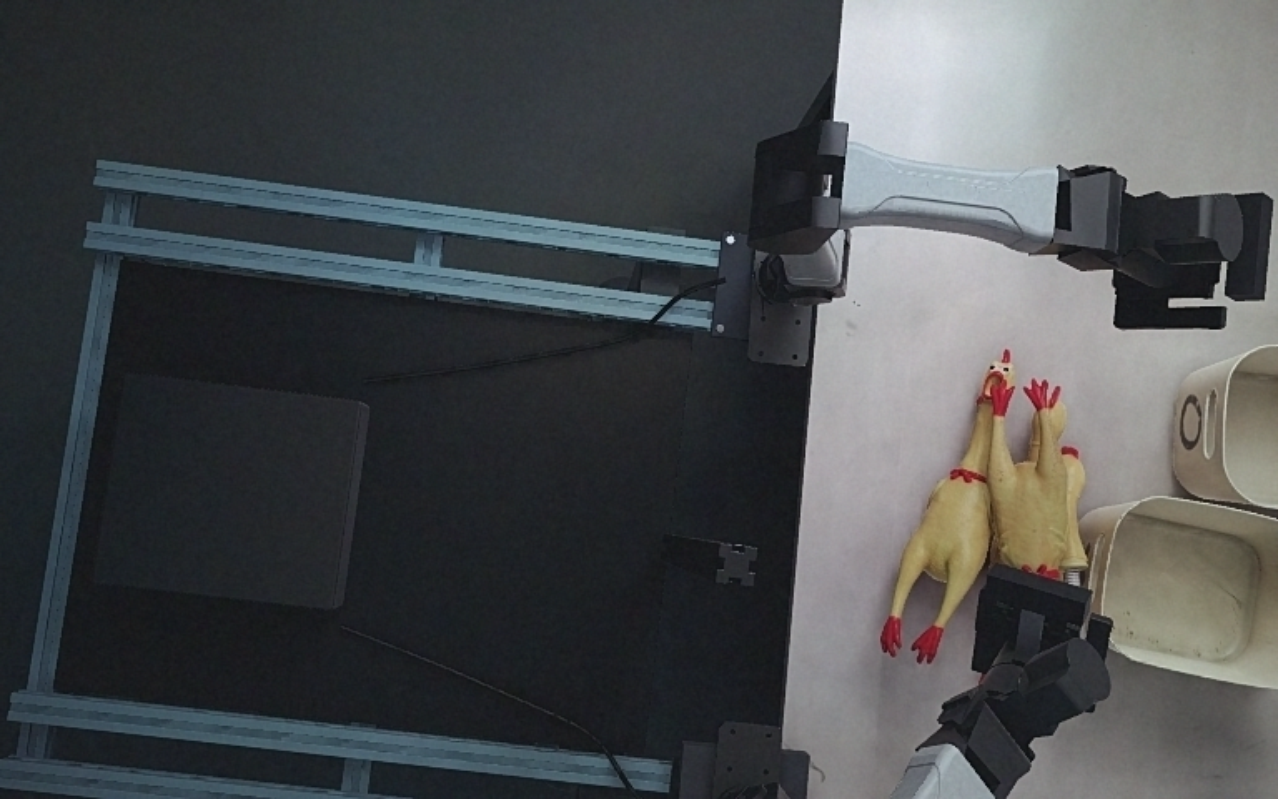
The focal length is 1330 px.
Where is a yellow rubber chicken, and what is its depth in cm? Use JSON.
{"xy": [1042, 496], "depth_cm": 144.7}
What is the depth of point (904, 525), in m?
1.549
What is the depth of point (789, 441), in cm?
205.4
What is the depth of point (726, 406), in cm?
205.2
